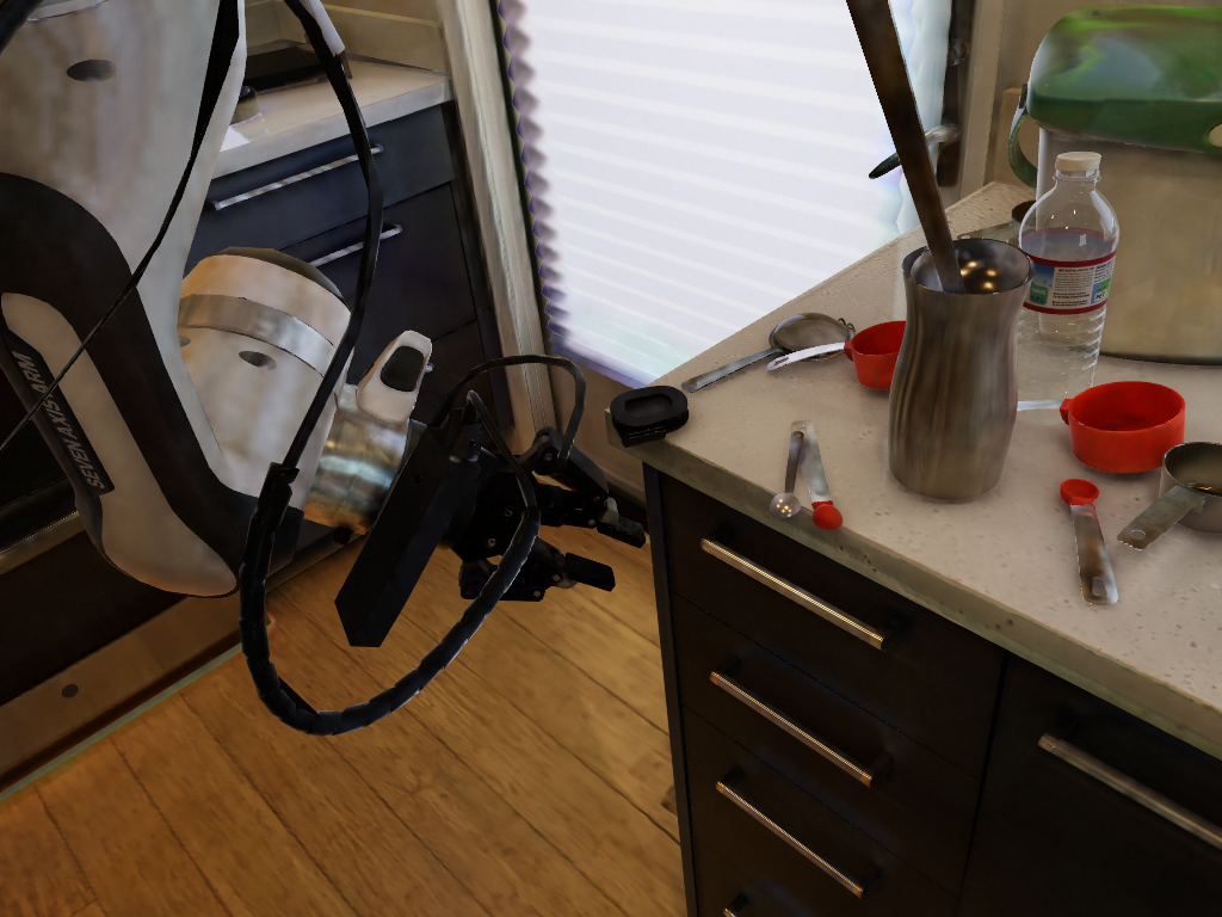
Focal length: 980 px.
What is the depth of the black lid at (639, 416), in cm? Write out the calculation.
True size ≈ 6.4 cm
Edges: (612, 423), (688, 404)
Size in the image = √((688 − 612)² + (423 − 404)²) = 78 px
Distance = focal length × true size ÷ size in the image = 980 × 6.4 ÷ 78 = 80.4 cm
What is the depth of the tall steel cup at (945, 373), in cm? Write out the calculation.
True size ≈ 7.9 cm
Edges: (895, 367), (1018, 382)
Size in the image = √((1018 − 895)² + (382 − 367)²) = 124 px
Distance = focal length × true size ÷ size in the image = 980 × 7.9 ÷ 124 = 62.4 cm
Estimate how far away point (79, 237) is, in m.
0.306
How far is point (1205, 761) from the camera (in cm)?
56.1
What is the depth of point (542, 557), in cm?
67.0
